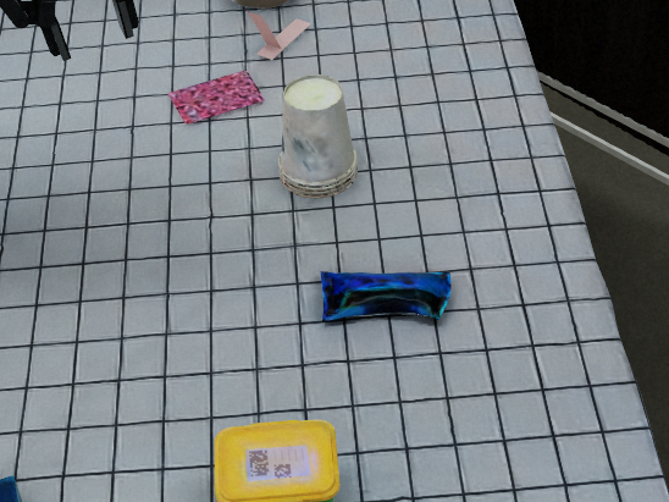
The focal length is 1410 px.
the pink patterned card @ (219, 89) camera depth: 4.7 feet
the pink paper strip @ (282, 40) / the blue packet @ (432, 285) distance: 1.3 feet
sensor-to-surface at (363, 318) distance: 3.9 feet
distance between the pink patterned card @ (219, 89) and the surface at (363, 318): 1.1 feet
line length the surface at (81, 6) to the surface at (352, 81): 1.1 feet
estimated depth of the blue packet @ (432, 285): 3.9 feet
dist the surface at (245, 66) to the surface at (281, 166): 0.6 feet
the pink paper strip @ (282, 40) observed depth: 4.9 feet
